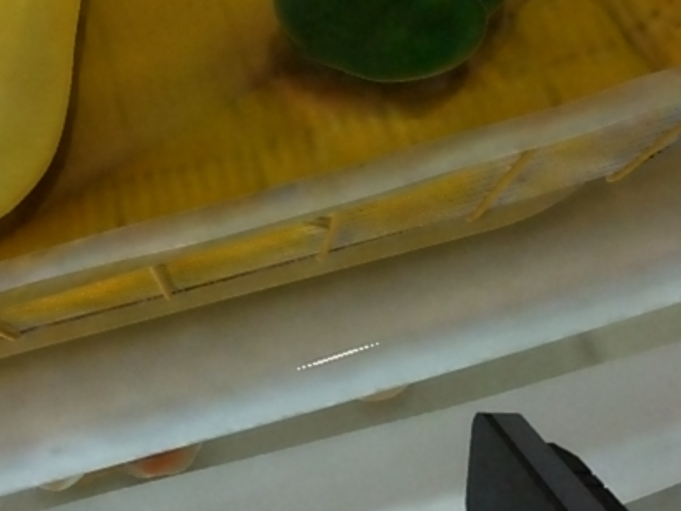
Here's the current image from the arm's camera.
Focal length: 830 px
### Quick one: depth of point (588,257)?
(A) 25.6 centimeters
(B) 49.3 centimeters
(A)

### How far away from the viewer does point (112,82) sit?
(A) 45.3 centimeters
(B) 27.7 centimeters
(B)

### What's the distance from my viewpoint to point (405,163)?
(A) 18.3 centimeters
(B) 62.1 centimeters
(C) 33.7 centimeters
(A)

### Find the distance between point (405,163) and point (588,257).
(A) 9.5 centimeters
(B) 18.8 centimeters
(A)

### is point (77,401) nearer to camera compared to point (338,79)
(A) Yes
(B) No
(A)

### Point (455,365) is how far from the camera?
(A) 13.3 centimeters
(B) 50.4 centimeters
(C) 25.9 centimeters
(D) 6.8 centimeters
(C)

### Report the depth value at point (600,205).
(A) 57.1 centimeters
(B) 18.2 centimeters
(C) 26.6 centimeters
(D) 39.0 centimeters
(C)

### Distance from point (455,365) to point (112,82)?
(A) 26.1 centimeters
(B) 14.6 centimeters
(B)

